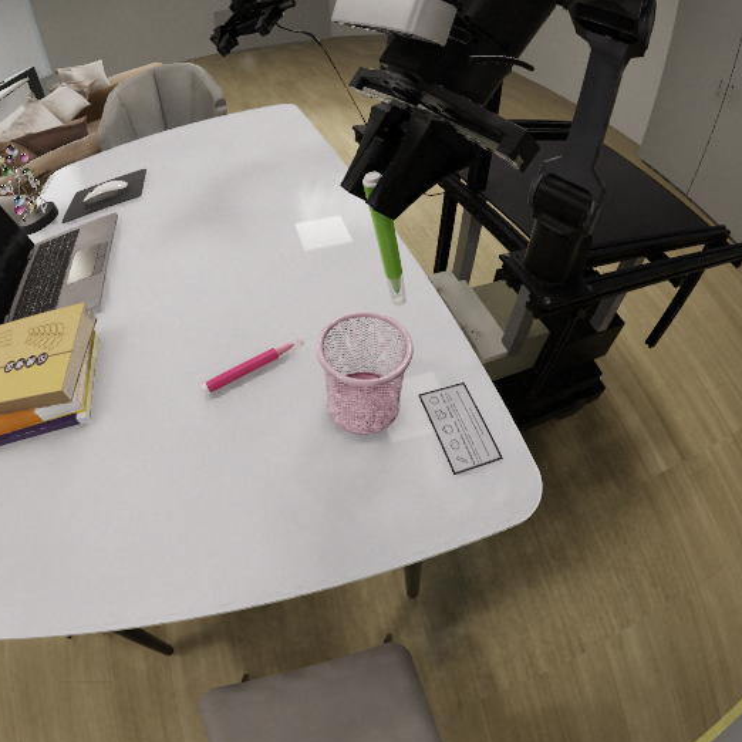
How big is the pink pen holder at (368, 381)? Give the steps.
True size ~ 12.5 cm
Edges: (364, 311), (364, 434)
Apparent size = 434 - 311 = 123 px
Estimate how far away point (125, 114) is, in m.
1.154
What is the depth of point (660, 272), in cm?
58.3
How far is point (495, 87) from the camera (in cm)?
19.6
